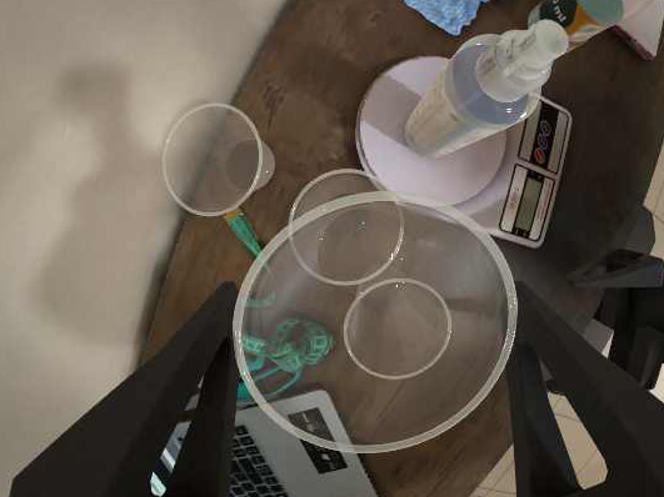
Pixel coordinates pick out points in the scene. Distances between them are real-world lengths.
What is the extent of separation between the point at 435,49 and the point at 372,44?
0.07 m

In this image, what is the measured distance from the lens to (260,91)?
34.5 centimetres

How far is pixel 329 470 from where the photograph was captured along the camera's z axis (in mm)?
397

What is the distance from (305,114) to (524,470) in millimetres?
339

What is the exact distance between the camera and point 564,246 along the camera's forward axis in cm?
36.0

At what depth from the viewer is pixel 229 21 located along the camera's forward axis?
0.27m

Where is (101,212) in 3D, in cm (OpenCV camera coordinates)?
(-17.1, -2.6, 24.0)

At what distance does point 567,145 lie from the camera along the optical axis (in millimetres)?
328

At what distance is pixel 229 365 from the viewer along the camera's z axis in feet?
0.31

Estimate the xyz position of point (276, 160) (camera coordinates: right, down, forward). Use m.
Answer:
(-0.054, -0.086, 0.356)

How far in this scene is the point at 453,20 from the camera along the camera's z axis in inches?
12.59

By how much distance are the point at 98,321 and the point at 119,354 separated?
97 millimetres

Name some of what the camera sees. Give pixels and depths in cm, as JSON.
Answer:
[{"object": "spray bottle", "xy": [478, 116], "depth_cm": 15.3}, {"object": "clear plastic cup", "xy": [420, 321], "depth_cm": 15.4}]

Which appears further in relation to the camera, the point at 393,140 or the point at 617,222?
the point at 617,222

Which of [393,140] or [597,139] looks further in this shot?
[597,139]

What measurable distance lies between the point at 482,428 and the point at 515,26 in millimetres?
478

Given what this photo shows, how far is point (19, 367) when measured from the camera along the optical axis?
0.19 m

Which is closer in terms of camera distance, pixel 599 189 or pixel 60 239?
pixel 60 239
